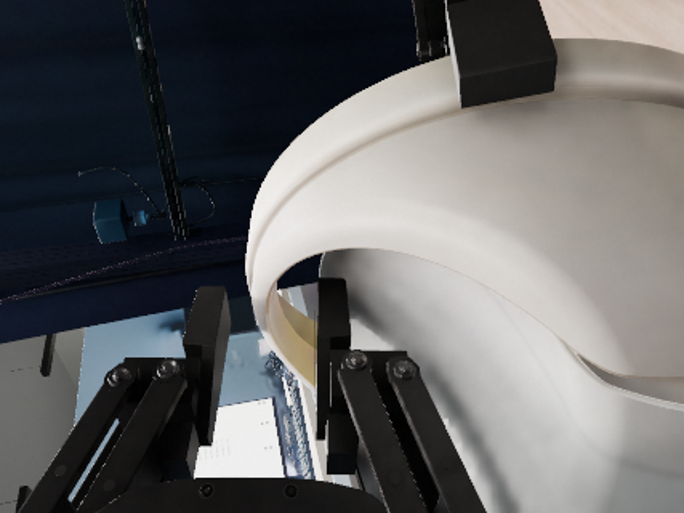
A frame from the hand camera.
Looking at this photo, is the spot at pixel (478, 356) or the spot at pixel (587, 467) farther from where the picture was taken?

the spot at pixel (478, 356)

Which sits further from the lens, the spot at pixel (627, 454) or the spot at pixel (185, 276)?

the spot at pixel (185, 276)

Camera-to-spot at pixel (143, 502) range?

9.2 cm

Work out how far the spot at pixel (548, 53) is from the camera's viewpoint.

8.5 cm

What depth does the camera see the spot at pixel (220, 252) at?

163.4 cm

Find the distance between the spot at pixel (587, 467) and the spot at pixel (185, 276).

166.5 cm

